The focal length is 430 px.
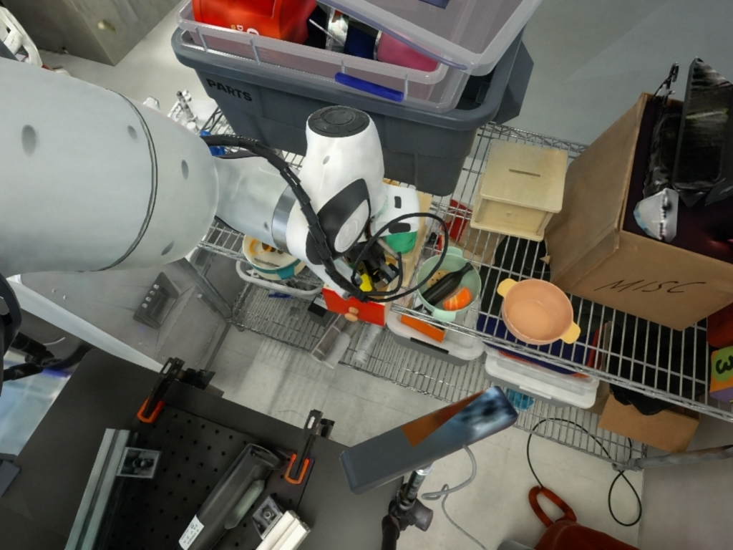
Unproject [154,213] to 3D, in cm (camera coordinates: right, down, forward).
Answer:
(-12.1, -3.5, 24.4)

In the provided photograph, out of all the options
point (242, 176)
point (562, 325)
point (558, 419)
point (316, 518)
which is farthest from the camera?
point (558, 419)

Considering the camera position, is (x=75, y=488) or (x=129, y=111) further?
(x=75, y=488)

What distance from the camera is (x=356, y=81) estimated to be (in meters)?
0.673

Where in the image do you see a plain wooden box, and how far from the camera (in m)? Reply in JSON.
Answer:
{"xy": [535, 193], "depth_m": 0.801}

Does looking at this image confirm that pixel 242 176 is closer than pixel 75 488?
Yes

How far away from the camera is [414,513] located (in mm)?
579

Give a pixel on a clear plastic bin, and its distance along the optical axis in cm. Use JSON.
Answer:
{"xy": [346, 66], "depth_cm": 70.2}

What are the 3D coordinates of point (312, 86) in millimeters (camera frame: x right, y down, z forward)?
(-92, -323, 732)

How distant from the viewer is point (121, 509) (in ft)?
2.105

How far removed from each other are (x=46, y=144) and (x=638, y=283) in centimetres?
80.1

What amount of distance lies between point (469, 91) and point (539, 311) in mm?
572

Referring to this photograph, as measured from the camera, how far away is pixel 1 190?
0.181m

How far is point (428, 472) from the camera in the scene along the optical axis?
45.7 cm

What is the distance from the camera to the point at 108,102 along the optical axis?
0.748 ft

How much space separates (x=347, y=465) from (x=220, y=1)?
74.8cm

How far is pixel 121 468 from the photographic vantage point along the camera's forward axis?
62.9 centimetres

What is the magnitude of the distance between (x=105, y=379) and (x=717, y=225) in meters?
1.028

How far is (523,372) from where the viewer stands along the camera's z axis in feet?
3.863
